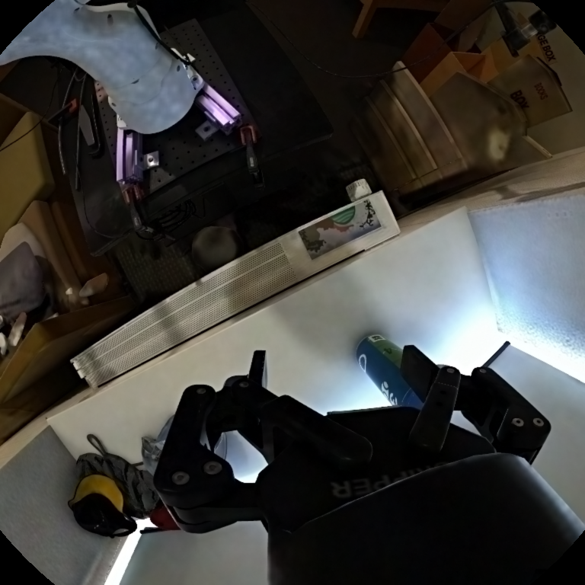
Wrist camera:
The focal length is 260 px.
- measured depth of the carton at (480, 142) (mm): 576
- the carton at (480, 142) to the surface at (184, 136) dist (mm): 844
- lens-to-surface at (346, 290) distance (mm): 460
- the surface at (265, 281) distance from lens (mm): 614
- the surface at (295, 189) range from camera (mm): 1180
